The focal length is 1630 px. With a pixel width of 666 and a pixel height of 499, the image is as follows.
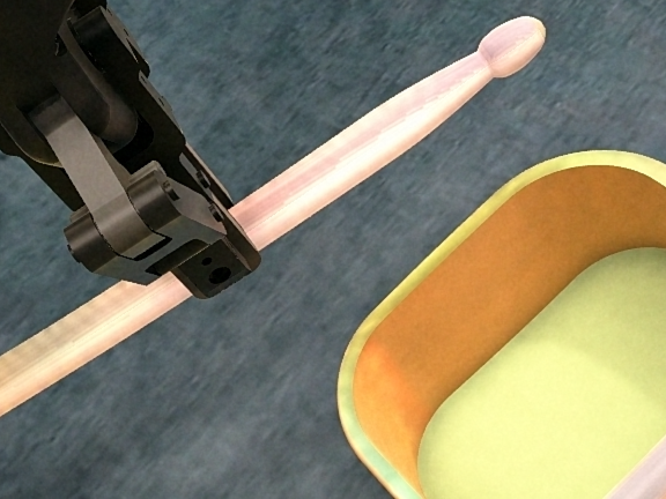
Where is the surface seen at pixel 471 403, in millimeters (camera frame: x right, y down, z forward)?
(43, 48, 507)

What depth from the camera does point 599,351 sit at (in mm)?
499

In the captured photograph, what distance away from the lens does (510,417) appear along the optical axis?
49.9 centimetres

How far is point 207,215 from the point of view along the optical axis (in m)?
0.397

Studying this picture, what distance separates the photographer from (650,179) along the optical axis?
467 mm

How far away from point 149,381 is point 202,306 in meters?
0.032

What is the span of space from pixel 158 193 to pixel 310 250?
0.706ft

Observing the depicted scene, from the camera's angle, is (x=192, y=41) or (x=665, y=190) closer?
(x=665, y=190)

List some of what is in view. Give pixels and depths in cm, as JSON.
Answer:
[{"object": "wooden stick", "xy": [39, 366], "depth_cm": 46.1}]

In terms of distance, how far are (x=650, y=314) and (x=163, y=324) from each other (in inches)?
6.91

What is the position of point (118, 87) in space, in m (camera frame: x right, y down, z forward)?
(-0.051, -0.039, 0.385)

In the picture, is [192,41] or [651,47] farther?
[192,41]

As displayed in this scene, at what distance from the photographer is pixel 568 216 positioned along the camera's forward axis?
0.496m

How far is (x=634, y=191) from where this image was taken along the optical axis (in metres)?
0.481

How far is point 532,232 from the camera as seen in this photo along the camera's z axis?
0.494 m

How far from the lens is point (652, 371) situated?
0.489 meters

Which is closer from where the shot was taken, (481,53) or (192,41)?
(481,53)

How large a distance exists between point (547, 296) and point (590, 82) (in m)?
0.088
